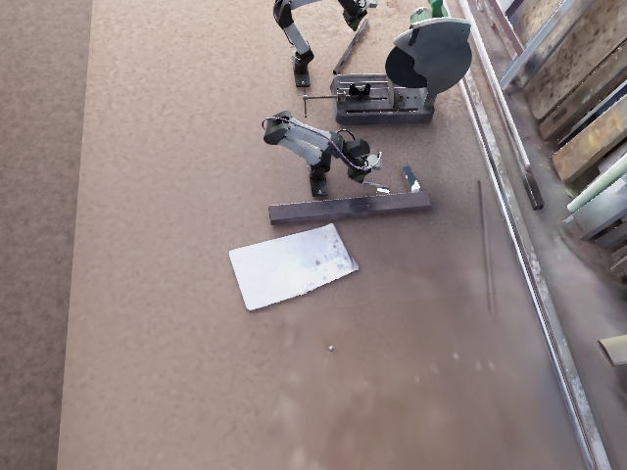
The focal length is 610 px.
Camera distance of point (x=188, y=331), in feet?
7.4

Estimate the camera's range to the dark steel beam @ (x=354, y=209). Give it in feet.
8.2

How far would I have to move to get from the chop saw @ (x=420, y=58) to the white sheet @ (x=288, y=273) in a straight line, in feet?
3.3

I need to know if the chop saw @ (x=420, y=58) is closer than 4.4 feet to the camera. Return a boolean.
False

Point (x=458, y=189) or point (x=343, y=371), farther from camera?
point (x=458, y=189)

